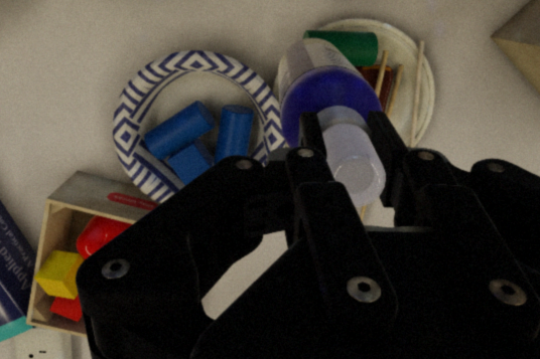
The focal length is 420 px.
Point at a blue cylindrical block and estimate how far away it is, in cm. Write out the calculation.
Pixel: (164, 143)
Opposite edges: (149, 149), (209, 111)
Size in pixels = sqrt((209 - 149)**2 + (149 - 111)**2) = 71 px
Physical size ~ 6.3 cm
Depth = focal length * physical size / size in pixels = 420 * 6.3 / 71 = 37.3 cm
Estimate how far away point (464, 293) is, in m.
0.077
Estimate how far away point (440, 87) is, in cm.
39.1
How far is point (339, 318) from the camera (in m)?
0.071
